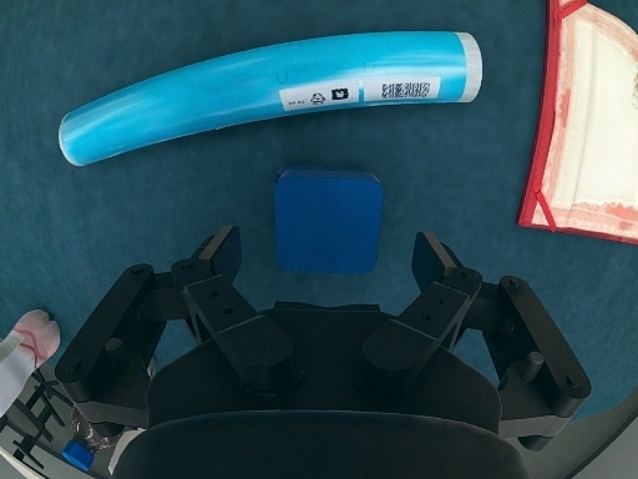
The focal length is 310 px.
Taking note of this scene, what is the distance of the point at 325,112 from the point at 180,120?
100 mm

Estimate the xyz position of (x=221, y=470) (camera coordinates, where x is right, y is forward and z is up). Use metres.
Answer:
(-0.009, 0.023, -0.021)

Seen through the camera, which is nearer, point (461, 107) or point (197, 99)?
point (197, 99)

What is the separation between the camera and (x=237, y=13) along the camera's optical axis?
17.9 cm

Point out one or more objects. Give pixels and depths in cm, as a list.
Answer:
- blue block [312,207]: 17.8 cm
- bright blue long roll [128,122]: 16.9 cm

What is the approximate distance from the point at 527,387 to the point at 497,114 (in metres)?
0.210

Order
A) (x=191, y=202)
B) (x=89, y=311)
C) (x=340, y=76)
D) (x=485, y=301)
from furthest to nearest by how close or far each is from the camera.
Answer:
(x=89, y=311) → (x=191, y=202) → (x=340, y=76) → (x=485, y=301)

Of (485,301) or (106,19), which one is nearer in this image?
(485,301)

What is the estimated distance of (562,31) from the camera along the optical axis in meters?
0.159

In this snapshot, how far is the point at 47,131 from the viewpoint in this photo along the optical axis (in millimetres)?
212

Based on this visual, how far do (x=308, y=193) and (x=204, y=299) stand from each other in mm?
107

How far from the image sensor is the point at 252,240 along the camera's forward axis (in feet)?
0.825

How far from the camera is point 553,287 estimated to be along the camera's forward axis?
0.862 feet

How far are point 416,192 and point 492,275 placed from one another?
11.3cm

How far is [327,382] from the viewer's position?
0.207ft

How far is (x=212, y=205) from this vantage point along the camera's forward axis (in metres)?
0.240

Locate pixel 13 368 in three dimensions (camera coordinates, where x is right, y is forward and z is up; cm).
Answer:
(-35.6, 21.7, -15.0)

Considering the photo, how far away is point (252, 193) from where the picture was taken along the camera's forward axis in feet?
0.773
